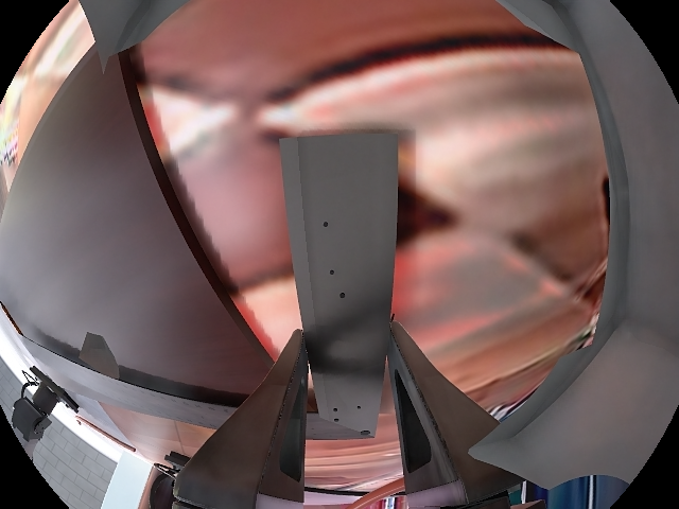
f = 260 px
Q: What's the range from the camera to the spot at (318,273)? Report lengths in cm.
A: Maybe 8.1 cm.
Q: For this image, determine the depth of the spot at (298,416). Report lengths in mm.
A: The spot at (298,416) sits about 83 mm away.
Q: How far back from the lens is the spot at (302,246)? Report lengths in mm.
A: I'd say 77 mm.
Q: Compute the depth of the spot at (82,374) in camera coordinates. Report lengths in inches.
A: Depth: 5.1 in.
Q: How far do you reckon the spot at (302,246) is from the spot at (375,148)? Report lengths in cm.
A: It comes to 3.5 cm.
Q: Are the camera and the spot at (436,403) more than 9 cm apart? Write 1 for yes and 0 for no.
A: 0
